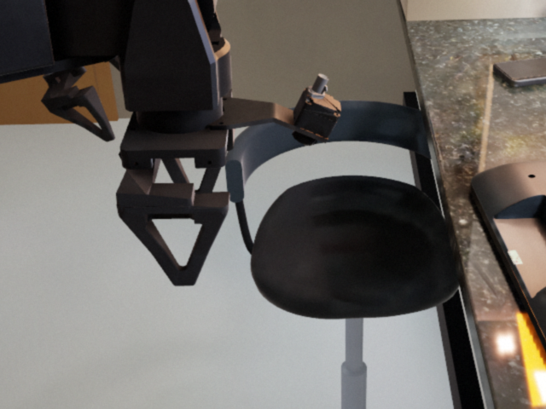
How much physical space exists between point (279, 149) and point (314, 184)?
111 millimetres

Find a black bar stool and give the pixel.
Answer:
(353, 243)

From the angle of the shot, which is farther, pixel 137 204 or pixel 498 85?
pixel 498 85

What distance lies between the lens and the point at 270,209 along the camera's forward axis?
1552mm

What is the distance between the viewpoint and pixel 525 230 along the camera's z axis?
34.36 inches

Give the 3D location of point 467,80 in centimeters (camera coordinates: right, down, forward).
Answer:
(31.5, -20.2, 127.1)

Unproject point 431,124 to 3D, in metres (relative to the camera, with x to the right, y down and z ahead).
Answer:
(0.231, -0.116, 1.142)

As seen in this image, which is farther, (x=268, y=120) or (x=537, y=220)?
(x=537, y=220)

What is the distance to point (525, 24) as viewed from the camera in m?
1.48

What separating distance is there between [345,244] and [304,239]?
0.08 meters

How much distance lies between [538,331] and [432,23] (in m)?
0.90

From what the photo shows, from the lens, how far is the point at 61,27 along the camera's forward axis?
465 mm

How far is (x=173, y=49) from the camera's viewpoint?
1.514 ft

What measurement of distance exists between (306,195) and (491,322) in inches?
33.04

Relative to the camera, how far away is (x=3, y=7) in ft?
1.42

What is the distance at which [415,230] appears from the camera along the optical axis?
1504mm

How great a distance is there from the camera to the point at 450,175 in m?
1.01
